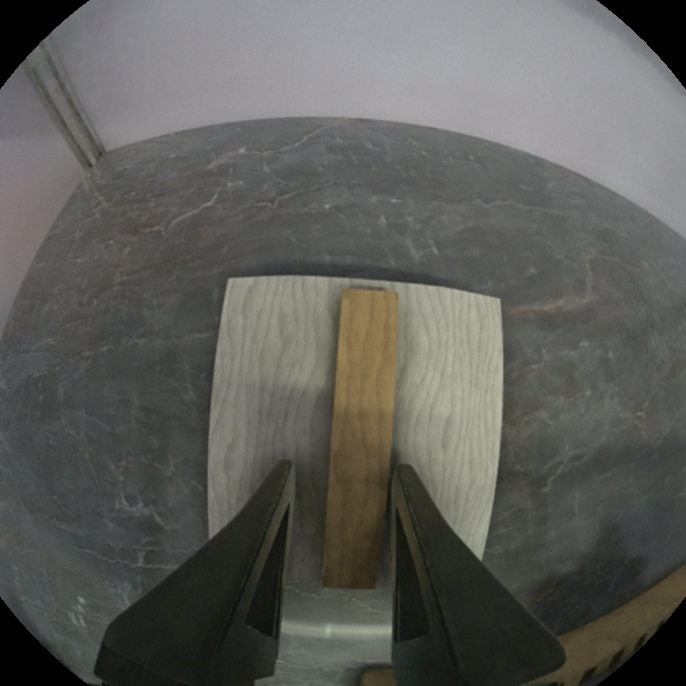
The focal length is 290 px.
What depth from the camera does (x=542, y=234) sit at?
169mm

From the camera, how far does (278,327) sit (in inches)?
4.31

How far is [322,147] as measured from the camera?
0.640 feet

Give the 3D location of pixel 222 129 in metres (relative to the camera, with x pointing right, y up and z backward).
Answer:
(-0.114, 0.203, -0.212)

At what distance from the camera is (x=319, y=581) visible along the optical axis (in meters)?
0.090

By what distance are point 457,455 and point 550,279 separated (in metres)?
0.136

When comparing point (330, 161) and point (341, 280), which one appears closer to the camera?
point (341, 280)

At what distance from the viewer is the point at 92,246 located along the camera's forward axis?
6.50 inches

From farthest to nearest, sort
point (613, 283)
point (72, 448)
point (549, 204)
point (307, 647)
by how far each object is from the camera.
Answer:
point (549, 204)
point (613, 283)
point (72, 448)
point (307, 647)

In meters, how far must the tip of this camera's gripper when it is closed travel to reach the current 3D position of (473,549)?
0.070

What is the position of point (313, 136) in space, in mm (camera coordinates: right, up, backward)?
(-24, 172, -202)

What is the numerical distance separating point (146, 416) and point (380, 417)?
117 millimetres

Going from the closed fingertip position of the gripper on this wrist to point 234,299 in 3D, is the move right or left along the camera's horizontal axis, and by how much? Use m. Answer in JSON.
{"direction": "left", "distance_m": 0.045}

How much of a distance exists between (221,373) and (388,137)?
0.734ft

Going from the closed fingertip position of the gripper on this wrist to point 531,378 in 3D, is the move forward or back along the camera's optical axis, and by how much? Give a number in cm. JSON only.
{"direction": "forward", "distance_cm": 3.8}

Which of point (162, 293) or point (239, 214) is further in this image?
point (239, 214)

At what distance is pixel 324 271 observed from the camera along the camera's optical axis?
0.153 m

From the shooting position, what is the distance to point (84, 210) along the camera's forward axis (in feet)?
0.600

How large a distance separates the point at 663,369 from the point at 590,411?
0.376ft

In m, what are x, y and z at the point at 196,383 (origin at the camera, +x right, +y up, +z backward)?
(-0.071, -0.020, -0.130)

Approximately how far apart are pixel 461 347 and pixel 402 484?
58 millimetres

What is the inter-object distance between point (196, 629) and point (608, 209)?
0.387 m

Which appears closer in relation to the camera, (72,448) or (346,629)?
(346,629)

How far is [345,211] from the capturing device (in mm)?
169

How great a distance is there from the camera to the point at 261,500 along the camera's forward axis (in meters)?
0.069

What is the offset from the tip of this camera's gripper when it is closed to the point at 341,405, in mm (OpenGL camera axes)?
(-1, 26, 0)

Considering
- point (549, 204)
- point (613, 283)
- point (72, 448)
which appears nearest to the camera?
point (72, 448)
